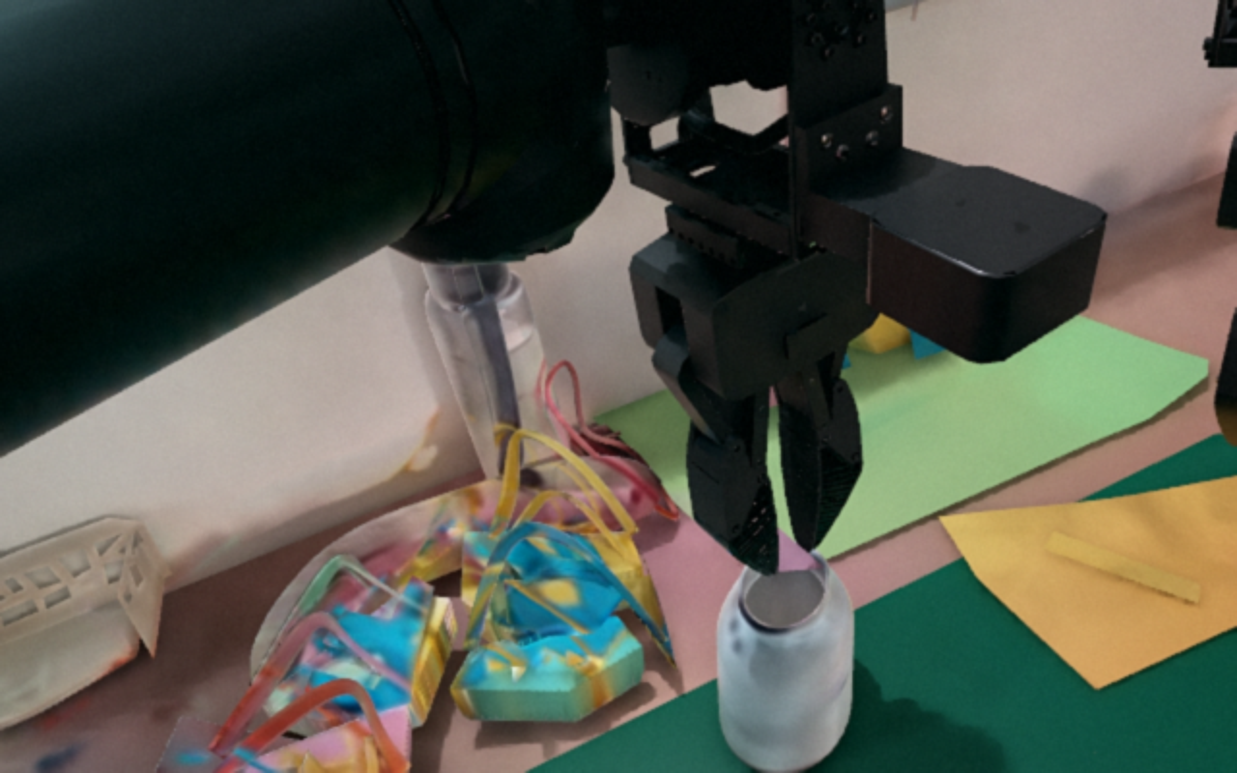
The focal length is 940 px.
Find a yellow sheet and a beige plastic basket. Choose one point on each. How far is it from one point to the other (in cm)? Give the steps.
Yellow sheet: pixel (1000, 551), depth: about 56.9 cm
Beige plastic basket: pixel (107, 613), depth: about 64.5 cm
Gap in the image plane: about 58.5 cm
Depth gap = 64.5 - 56.9 = 7.6 cm
Distance = sqrt(gap in the image plane^2 + depth gap^2) = sqrt(58.5^2 + 7.6^2) = 59.0 cm
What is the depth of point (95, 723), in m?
0.59
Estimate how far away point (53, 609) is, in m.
0.64
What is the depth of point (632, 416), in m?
0.75
